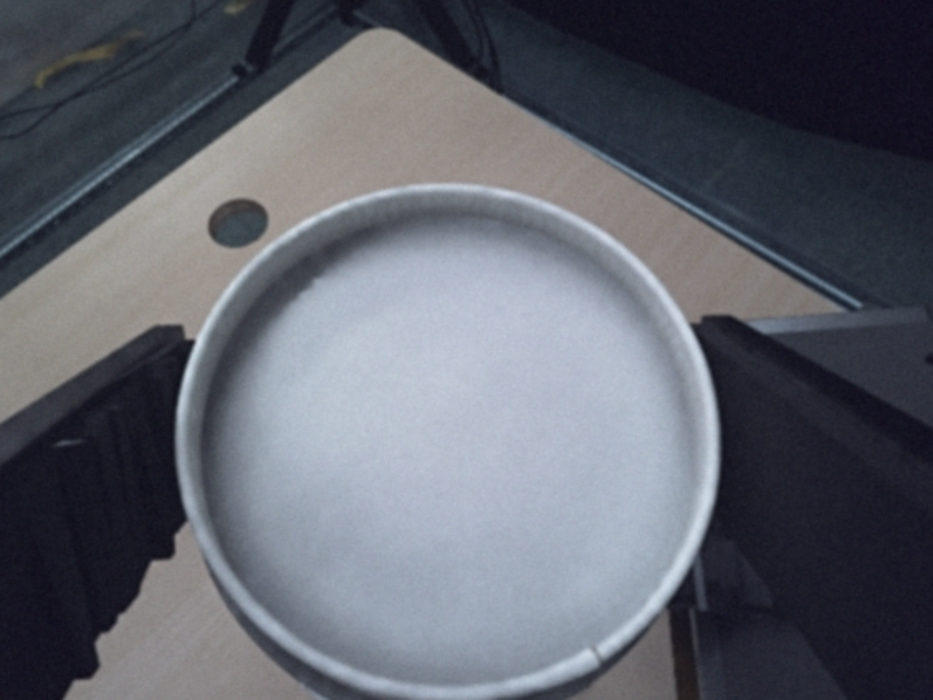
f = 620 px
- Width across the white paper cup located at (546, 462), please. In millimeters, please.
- about 60 millimeters
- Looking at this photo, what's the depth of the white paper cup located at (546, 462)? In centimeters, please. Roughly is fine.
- about 7 centimeters
